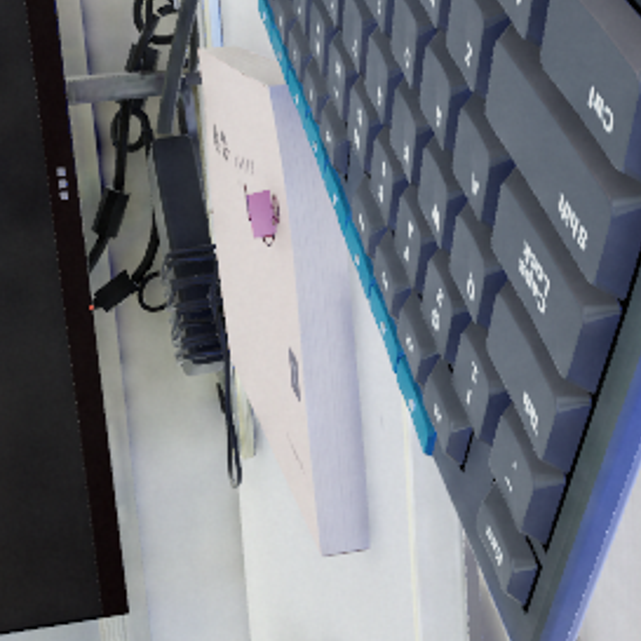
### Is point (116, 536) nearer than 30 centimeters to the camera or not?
No.

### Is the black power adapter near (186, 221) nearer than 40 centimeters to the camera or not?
No.

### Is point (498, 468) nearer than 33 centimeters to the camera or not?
Yes.

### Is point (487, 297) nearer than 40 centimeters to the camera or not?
Yes.

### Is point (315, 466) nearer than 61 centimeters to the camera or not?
Yes.

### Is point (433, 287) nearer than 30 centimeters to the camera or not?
Yes.

